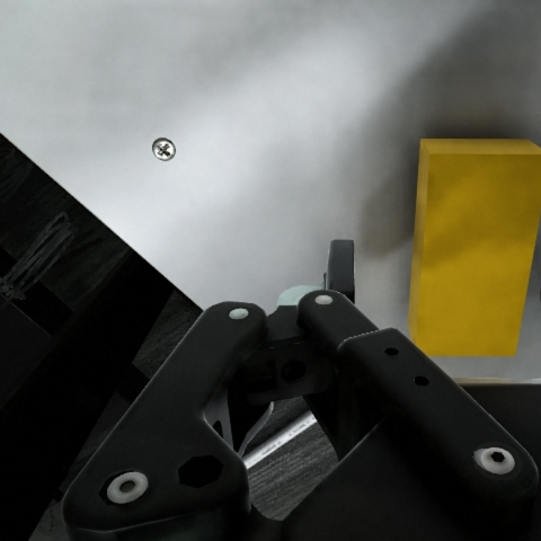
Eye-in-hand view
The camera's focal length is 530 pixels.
Prompt: To aim at pixel (x=334, y=15), must I shift up or down in what my camera sees? Return JSON.
Response: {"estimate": "up"}

Prompt: You're looking through the wrist camera. How would you move to aim straight at pixel (x=224, y=62), in cm? Return JSON. Use signs: + is right and up.
Response: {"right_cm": -6.6, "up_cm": 5.9}

Prompt: Sideways adjustment for pixel (x=165, y=210), in cm? Return JSON. Positive means right.
Response: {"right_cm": -9.0}

Prompt: camera to pixel (x=334, y=15) distance pls
(Unit: cm) Return JSON.
Response: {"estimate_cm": 14.8}

